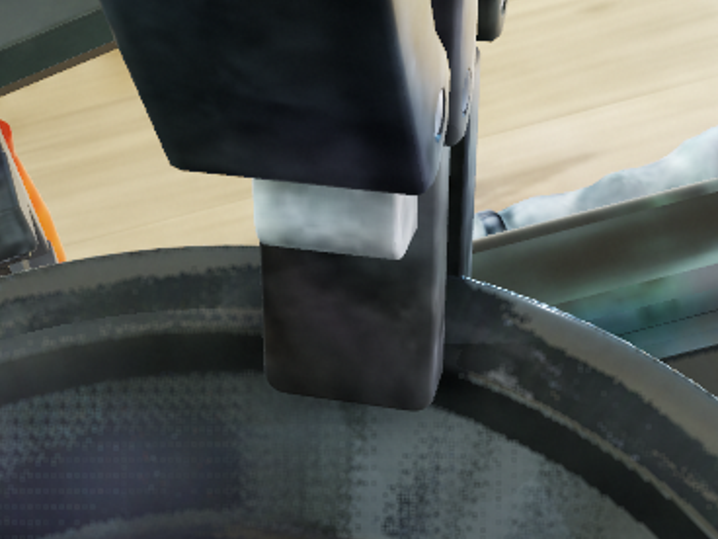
**I need the actual distance from the spot at 350,53 to the spot at 697,67, not the on-screen one.**
approximately 148.2 cm

**How far into the scene is the spot at 289,41, counting from the camera?**
approximately 16.3 cm

**what is distance of the spot at 697,67 to the camera**
approximately 160.9 cm

**Please compute the straight-line distance between the spot at 617,94 and the spot at 289,41.**
approximately 146.1 cm

